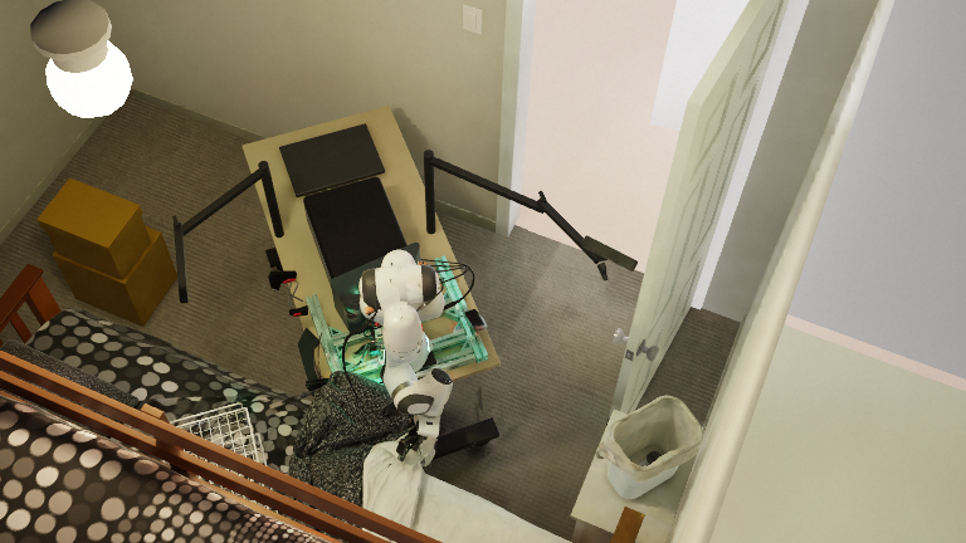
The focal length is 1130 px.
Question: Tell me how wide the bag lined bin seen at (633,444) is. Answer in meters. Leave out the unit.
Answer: 0.33

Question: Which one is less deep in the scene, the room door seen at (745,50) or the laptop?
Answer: room door

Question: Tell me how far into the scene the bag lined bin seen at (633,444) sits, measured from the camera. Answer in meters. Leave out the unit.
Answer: 3.55

